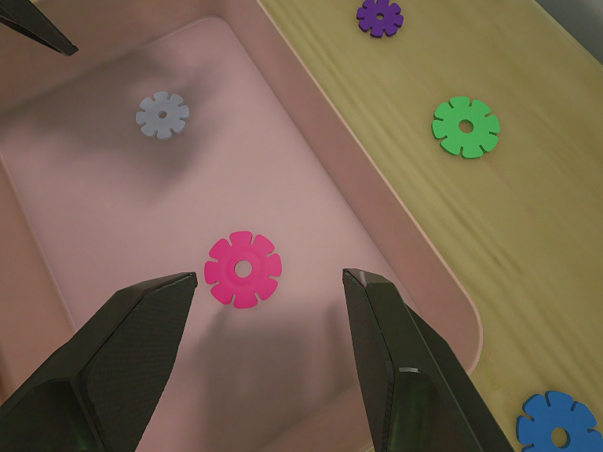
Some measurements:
Question: How far is the green snowflake block at pixel column 476, row 108 located from the pink snowflake block at pixel column 246, row 294?
Answer: About 18.1 cm

Question: How far is the spot at column 42, row 260 located from the white snowflake block at pixel column 176, row 102?
Answer: About 11.6 cm

Question: How far is the purple snowflake block at pixel column 364, row 23 located from the blue snowflake block at pixel column 575, row 425?
Answer: About 26.1 cm

Question: How far is the spot at column 299, row 177 located from the spot at column 300, row 72?
Answer: About 5.5 cm

Question: How far is the spot at column 366, row 191 located from the spot at column 243, row 60?
Answer: About 12.2 cm

Question: How far is the spot at column 230, row 60 located from the spot at column 268, row 431?
Answer: About 21.6 cm

Question: what is distance of the blue snowflake block at pixel column 575, row 425 to the camera
Answer: About 14.6 cm

Question: What is the distance between the camera and the spot at column 366, row 191?
Answer: About 14.5 cm

